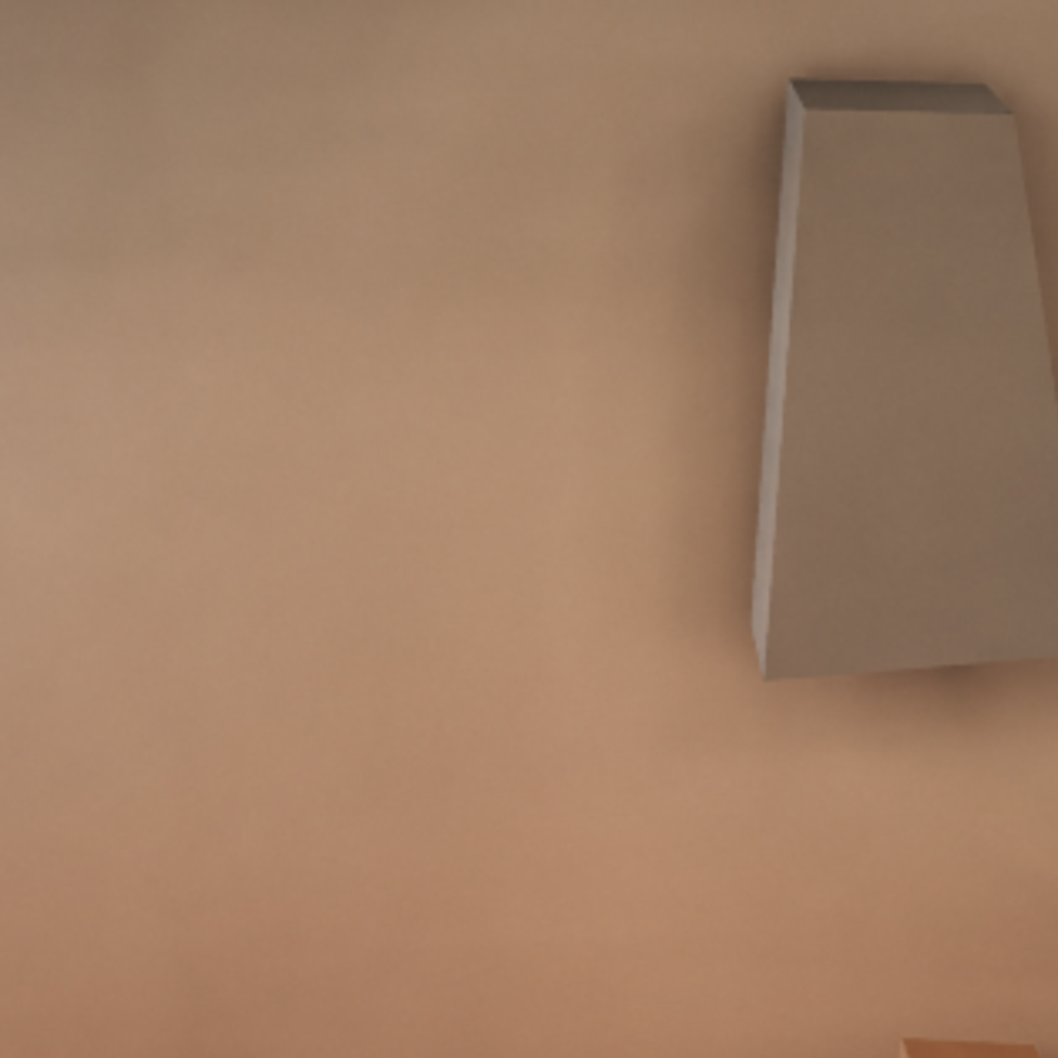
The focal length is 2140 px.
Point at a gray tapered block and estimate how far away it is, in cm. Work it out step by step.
Position in the image: (898, 455)
Endpoints: (876, 80), (925, 668)
Apparent span = sqrt((925 - 876)^2 + (668 - 80)^2) = 590 px
True span: about 15.2 cm
Depth = focal length * true span / apparent span = 2140 * 15.2 / 590 = 55.1 cm
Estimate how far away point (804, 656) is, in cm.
56.6
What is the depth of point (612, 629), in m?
0.603
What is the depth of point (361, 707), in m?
0.612
